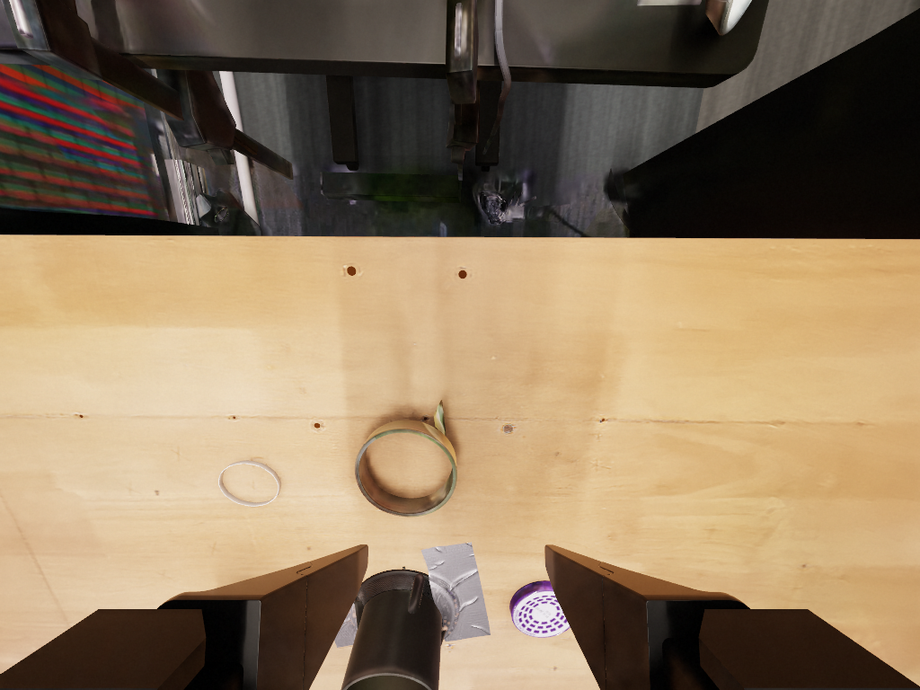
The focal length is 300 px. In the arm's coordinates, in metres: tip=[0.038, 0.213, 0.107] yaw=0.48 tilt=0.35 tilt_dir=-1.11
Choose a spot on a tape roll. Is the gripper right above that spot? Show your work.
Tape roll: at (405, 426)
Spot straight below the gripper: (458, 431)
Gap right in the picture ≈ -0.042 m
Gap up in the picture ≈ 0.015 m
Picture right, in the arm's axes = (cos(yaw), sin(yaw)) = (cos(0.48), sin(0.48)) = (0.887, 0.462)
Picture up, in the arm's axes = (-sin(yaw), cos(yaw)) = (-0.462, 0.887)
Move = gap right × picture right + gap up × picture up = -0.042 × (0.887, 0.462) + 0.015 × (-0.462, 0.887) = (-0.044, -0.006) m
Target = tip + move = (0.038, 0.213) + (-0.044, -0.006) = (-0.006, 0.207) m
Length of the move = √((-0.044)² + (-0.006)²) = 0.044 m
Lined up (within 0.02 m)? 0.044 ≥ 0.02, so no
